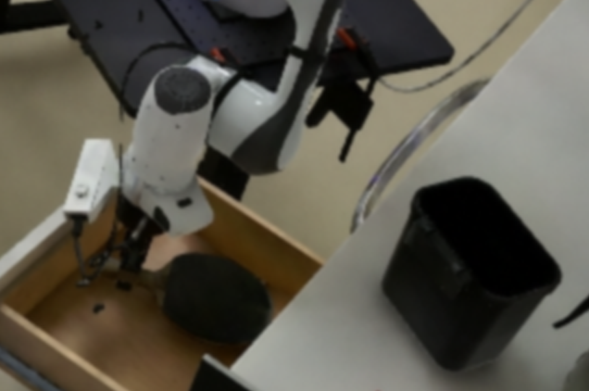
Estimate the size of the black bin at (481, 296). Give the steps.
Actual size ≈ 20.3 cm
Opposite edges: (411, 210), (515, 335)
Apparent size = sqrt((515 - 411)^2 + (335 - 210)^2) = 163 px
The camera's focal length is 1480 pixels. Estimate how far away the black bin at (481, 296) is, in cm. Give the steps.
Distance from the camera = focal length * actual size / apparent size = 1480 * 20.3 / 163 = 184.3 cm
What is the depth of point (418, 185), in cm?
207.4
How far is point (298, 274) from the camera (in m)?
2.06
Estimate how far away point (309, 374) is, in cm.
179.6
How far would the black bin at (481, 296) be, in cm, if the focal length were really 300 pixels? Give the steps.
Distance from the camera = focal length * actual size / apparent size = 300 * 20.3 / 163 = 37.4 cm
